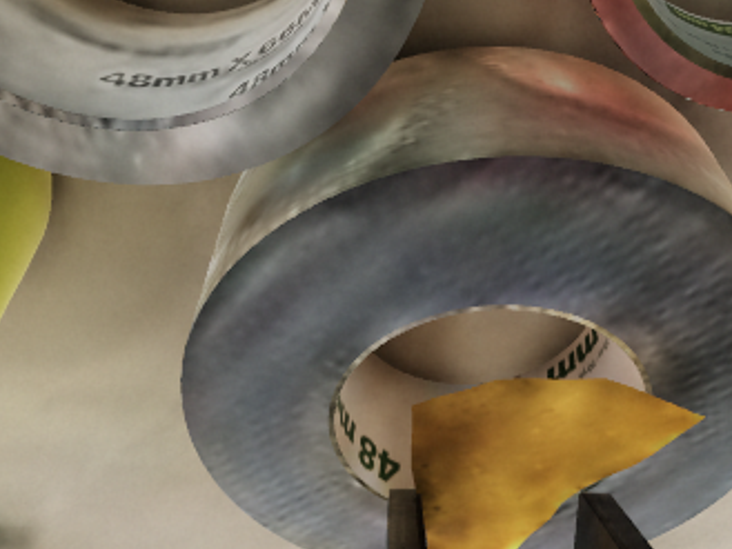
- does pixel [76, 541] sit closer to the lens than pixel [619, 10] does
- No
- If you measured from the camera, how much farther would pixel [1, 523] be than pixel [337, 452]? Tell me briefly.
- 109 millimetres behind.
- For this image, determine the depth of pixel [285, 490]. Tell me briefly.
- About 183 millimetres.
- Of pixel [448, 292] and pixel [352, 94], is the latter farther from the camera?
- No
